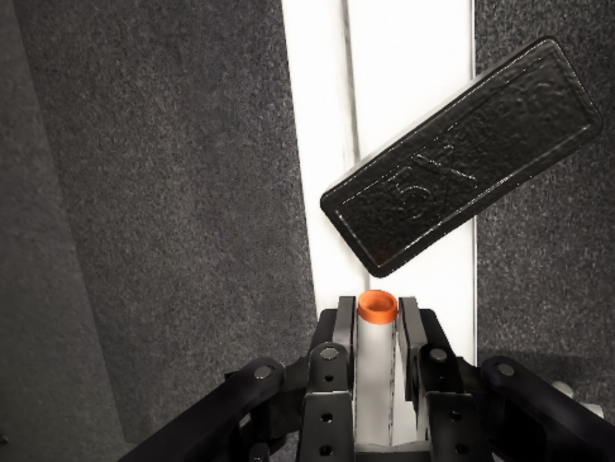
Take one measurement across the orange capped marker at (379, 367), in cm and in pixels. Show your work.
Real size ≈ 1.6 cm
Endpoints: (355, 367), (394, 368)
Apparent size = √((394 − 355)² + (368 − 367)²) = 39 px
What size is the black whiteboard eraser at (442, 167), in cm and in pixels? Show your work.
Real size ≈ 12.3 cm
Endpoints: (341, 235), (580, 77)
Apparent size = √((580 − 341)² + (235 − 77)²) = 287 px
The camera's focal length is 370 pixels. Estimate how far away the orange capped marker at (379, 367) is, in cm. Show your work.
Distance from the camera = focal length × real size / apparent size = 370 × 1.6 / 39 = 15.2 cm
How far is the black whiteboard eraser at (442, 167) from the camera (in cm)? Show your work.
Distance from the camera = focal length × real size / apparent size = 370 × 12.3 / 287 = 15.9 cm
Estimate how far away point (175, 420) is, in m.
0.089
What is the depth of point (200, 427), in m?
0.087
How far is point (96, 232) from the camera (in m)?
1.377
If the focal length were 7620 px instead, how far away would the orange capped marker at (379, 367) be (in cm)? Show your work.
Distance from the camera = focal length × real size / apparent size = 7620 × 1.6 / 39 = 312.6 cm
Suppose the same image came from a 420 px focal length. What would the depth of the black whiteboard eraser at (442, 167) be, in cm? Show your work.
Distance from the camera = focal length × real size / apparent size = 420 × 12.3 / 287 = 18.0 cm
